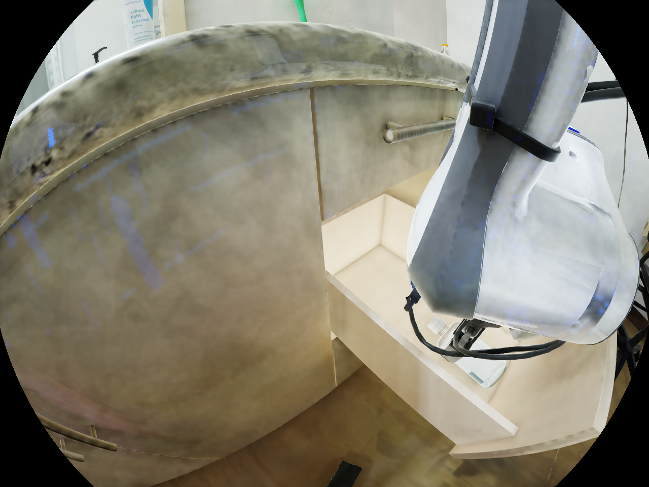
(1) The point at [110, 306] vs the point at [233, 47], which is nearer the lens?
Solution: the point at [233, 47]
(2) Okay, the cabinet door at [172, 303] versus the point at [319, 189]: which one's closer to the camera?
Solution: the cabinet door at [172, 303]
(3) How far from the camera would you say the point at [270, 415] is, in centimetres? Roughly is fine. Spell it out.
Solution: forty centimetres
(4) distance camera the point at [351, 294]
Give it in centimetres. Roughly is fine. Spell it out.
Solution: twenty-nine centimetres
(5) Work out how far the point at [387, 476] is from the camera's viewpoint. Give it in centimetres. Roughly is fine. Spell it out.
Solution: forty-one centimetres
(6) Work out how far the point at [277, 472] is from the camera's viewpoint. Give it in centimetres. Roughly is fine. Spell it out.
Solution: forty-four centimetres
